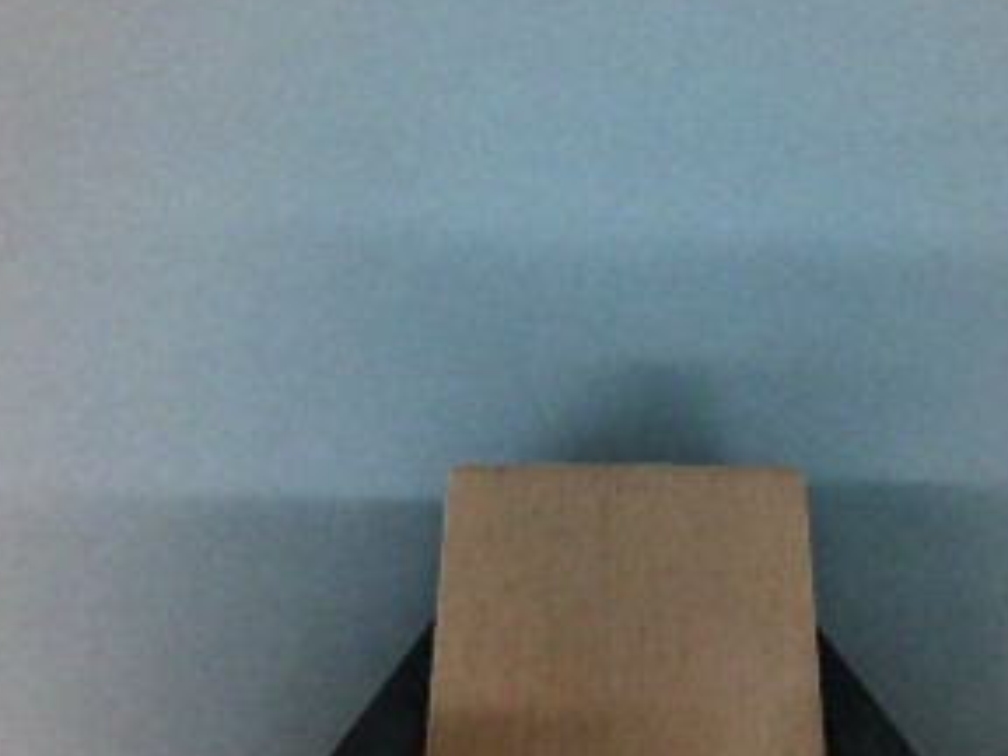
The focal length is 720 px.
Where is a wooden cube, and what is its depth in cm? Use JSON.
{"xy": [656, 656], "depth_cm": 8.3}
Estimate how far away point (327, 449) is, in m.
0.14
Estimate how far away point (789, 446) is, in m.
0.14
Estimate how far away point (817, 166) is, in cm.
15.2
